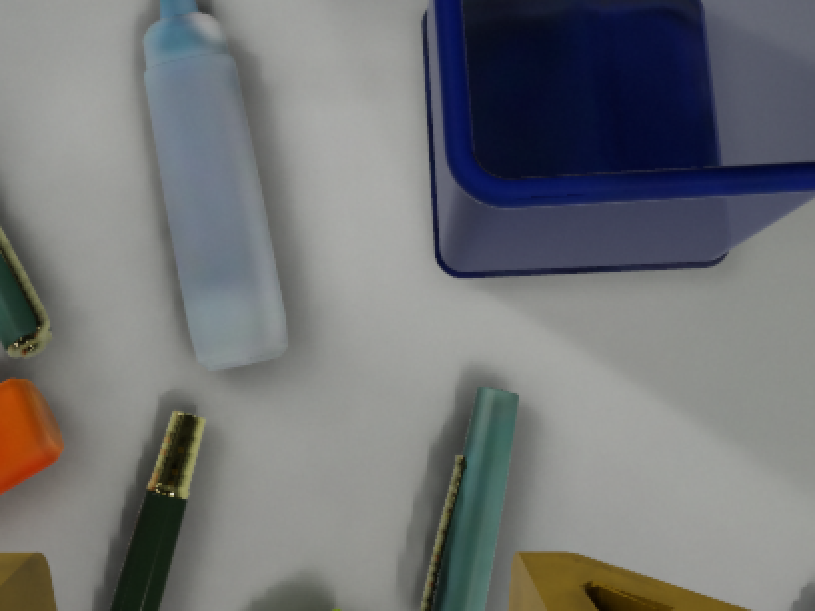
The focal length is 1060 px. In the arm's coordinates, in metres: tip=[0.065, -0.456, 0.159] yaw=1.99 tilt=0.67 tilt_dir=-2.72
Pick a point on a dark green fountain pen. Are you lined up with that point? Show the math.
Dark green fountain pen: pixel (172, 470)
Where the gripper would land if lowered straight down: (348, 520)
Gap right in the picture ~ -0.044 m
Gap up in the picture ~ 0.013 m
Picture right, in the arm's axes = (cos(yaw), sin(yaw)) = (cos(1.99), sin(1.99)) = (-0.407, 0.913)
Picture up, in the arm's axes = (-sin(yaw), cos(yaw)) = (-0.913, -0.407)
Move = gap right * picture right + gap up * picture up = -0.044 * (-0.407, 0.913) + 0.013 * (-0.913, -0.407) = (0.006, -0.045) m
Goal = tip + move = (0.065, -0.456) + (0.006, -0.045) = (0.071, -0.501) m
Distance to move = sqrt(0.006**2 + (-0.045)**2) = 0.045 m
Lined up (within 0.02 m)? 0.045 >= 0.02, so no
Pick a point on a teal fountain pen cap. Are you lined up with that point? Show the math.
Teal fountain pen cap: pixel (490, 472)
Where the gripper would land if lowered straight down: (348, 520)
Gap right in the picture ~ 0.035 m
Gap up in the picture ~ 0.013 m
Picture right, in the arm's axes = (cos(yaw), sin(yaw)) = (cos(1.99), sin(1.99)) = (-0.407, 0.913)
Picture up, in the arm's axes = (-sin(yaw), cos(yaw)) = (-0.913, -0.407)
Move = gap right * picture right + gap up * picture up = 0.035 * (-0.407, 0.913) + 0.013 * (-0.913, -0.407) = (-0.026, 0.027) m
Goal = tip + move = (0.065, -0.456) + (-0.026, 0.027) = (0.039, -0.429) m
Distance to move = sqrt((-0.026)**2 + 0.027**2) = 0.037 m
Lined up (within 0.02 m)? 0.037 >= 0.02, so no
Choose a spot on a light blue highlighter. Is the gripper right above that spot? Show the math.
Light blue highlighter: pixel (192, 160)
Where the gripper would land if lowered straight down: (348, 520)
Gap right in the picture ~ -0.040 m
Gap up in the picture ~ 0.092 m
Picture right, in the arm's axes = (cos(yaw), sin(yaw)) = (cos(1.99), sin(1.99)) = (-0.407, 0.913)
Picture up, in the arm's axes = (-sin(yaw), cos(yaw)) = (-0.913, -0.407)
Move = gap right * picture right + gap up * picture up = -0.040 * (-0.407, 0.913) + 0.092 * (-0.913, -0.407) = (-0.068, -0.074) m
Goal = tip + move = (0.065, -0.456) + (-0.068, -0.074) = (-0.003, -0.530) m
Distance to move = sqrt((-0.068)**2 + (-0.074)**2) = 0.100 m
Lined up (within 0.02 m)? 0.100 >= 0.02, so no
